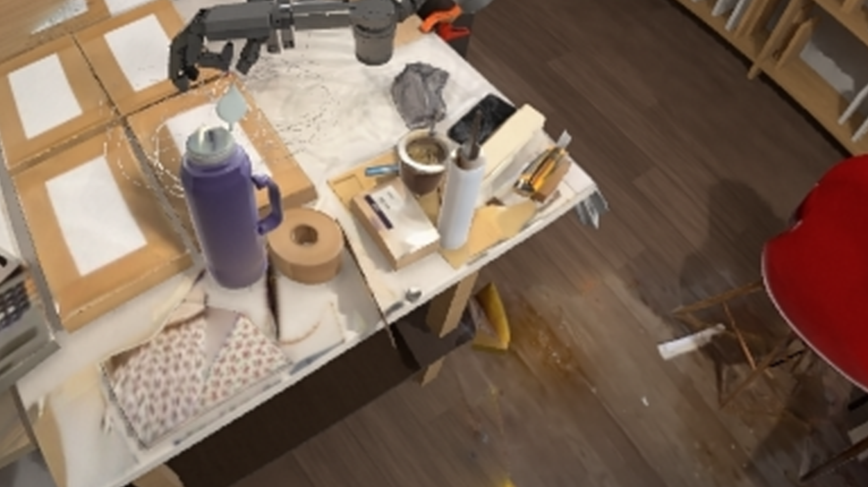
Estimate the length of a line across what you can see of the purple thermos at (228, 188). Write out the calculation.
True size ≈ 11.8 cm
Opposite edges: (185, 202), (268, 176)
Apparent size = √((268 - 185)² + (202 - 176)²) = 87 px
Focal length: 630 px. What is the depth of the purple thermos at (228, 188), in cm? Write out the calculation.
Depth = focal length × true size / apparent size = 630 × 11.8 / 87 = 85.4 cm
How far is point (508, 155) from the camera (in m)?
1.178
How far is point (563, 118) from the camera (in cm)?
268.5
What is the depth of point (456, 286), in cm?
141.6
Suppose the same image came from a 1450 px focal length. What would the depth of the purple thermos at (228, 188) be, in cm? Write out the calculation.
Depth = focal length × true size / apparent size = 1450 × 11.8 / 87 = 196.7 cm
